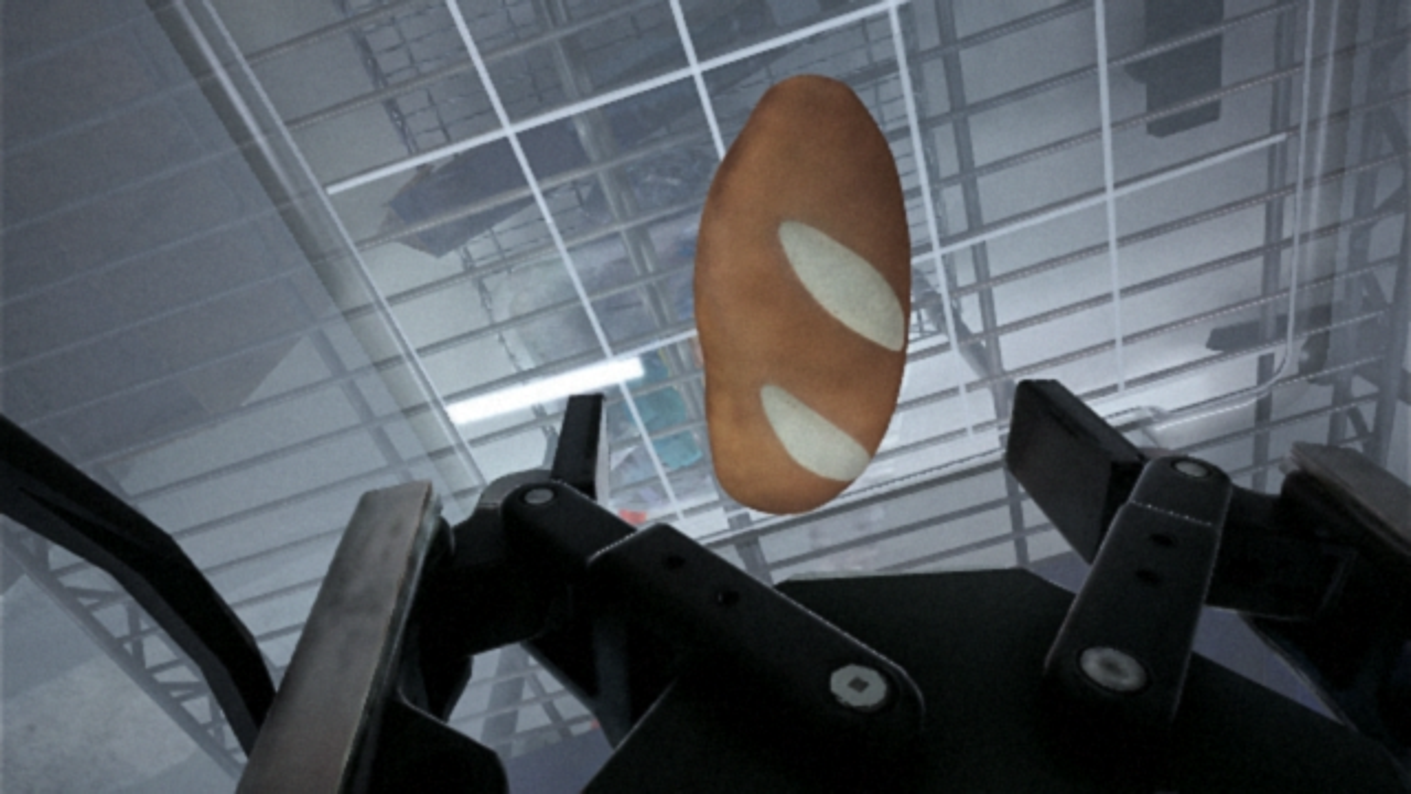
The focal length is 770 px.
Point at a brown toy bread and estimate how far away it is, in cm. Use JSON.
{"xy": [843, 320], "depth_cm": 21.0}
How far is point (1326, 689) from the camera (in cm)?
11.0
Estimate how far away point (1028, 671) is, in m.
0.09
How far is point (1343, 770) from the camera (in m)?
0.07
